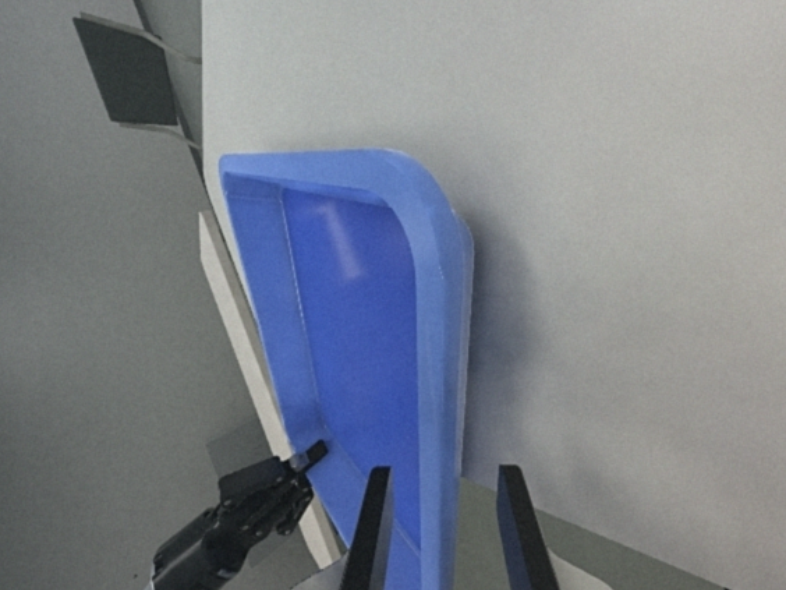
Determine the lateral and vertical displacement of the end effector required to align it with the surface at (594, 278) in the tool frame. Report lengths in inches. Move the gripper 2.0 in right and 2.5 in up.
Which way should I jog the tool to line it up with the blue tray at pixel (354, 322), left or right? Hmm, left.
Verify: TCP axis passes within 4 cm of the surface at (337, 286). Nope.
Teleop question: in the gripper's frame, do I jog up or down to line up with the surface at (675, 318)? For pointing at the surface at (675, 318), the required vertical shift in the tool frame is up.
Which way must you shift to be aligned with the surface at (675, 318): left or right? Going by the photo, right.
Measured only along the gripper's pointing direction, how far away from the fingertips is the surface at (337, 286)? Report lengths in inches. Looks like 6.3 in.
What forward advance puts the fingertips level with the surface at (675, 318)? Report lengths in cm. Estimated 0.6 cm.
